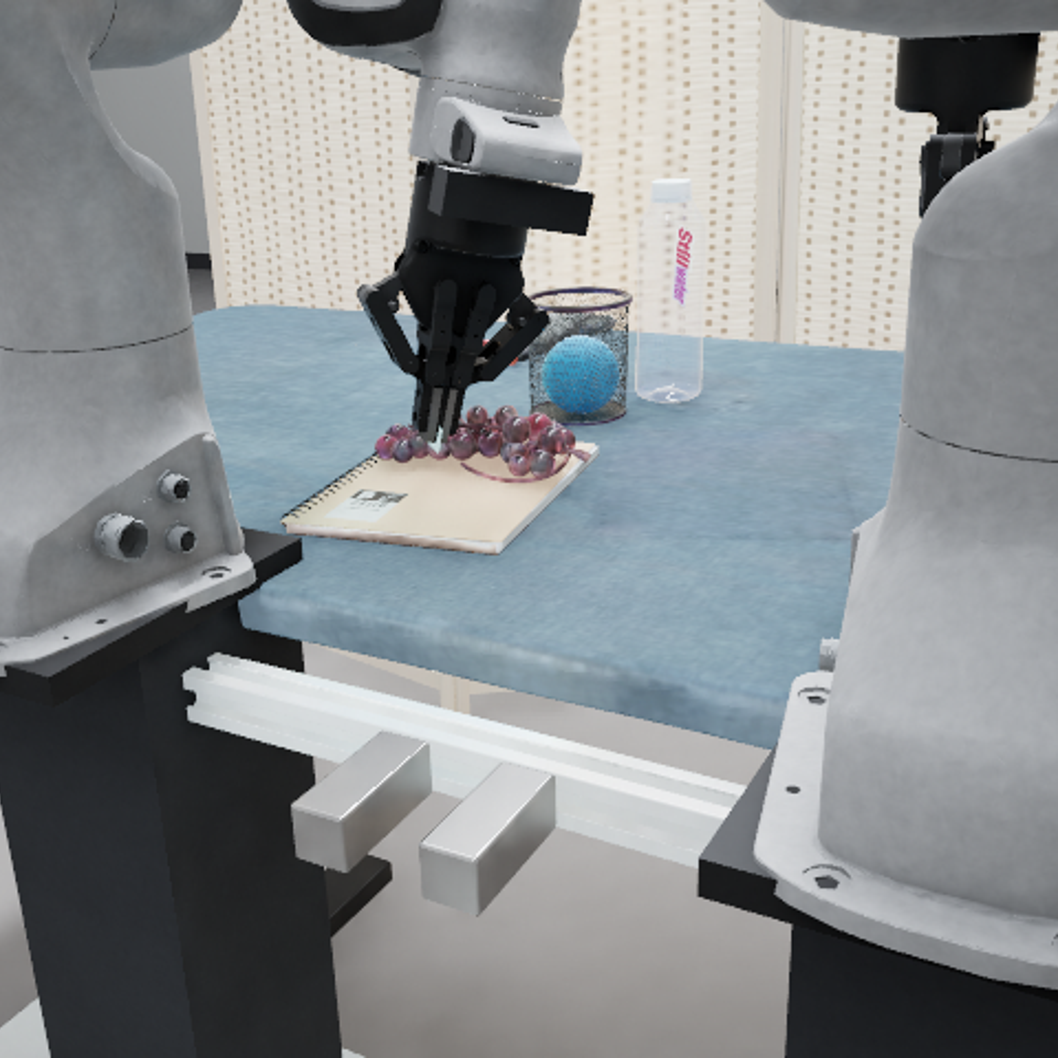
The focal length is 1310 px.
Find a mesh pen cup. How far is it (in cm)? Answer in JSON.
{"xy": [589, 417], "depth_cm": 103.4}
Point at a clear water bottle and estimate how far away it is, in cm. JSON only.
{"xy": [657, 344], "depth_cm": 106.9}
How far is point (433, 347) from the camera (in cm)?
81.9
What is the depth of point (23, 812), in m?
0.811
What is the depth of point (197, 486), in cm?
73.2
